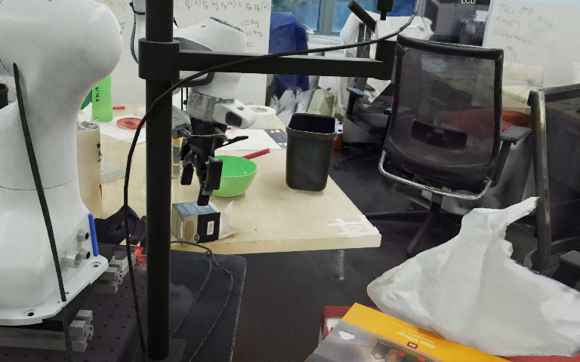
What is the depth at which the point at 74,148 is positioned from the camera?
78.0 centimetres

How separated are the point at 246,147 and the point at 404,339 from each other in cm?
83.9

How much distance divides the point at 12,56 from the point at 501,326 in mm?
951

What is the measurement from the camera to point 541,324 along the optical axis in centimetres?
107.3

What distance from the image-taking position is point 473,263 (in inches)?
44.68

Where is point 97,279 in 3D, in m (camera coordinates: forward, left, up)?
(0.827, 0.282, -0.144)

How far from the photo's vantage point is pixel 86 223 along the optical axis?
0.815m

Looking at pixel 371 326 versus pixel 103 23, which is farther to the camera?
pixel 371 326

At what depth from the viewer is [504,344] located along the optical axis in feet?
3.578

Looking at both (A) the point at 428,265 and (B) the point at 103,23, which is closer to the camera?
(B) the point at 103,23

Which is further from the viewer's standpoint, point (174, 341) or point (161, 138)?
point (174, 341)

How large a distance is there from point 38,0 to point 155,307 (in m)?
0.397

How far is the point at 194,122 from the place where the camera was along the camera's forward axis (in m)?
1.051

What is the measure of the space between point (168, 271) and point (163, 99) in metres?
0.217

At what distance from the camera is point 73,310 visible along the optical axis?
73.8cm

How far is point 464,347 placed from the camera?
1121 millimetres

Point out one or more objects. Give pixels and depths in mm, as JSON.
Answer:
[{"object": "black tea box", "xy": [185, 222], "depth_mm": 1110}, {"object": "white plastic bag", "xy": [515, 297], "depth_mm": 1093}, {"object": "black landfill bin", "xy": [303, 173], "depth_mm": 1423}]

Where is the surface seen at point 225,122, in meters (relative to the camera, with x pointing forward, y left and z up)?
(1.038, 0.118, 0.107)
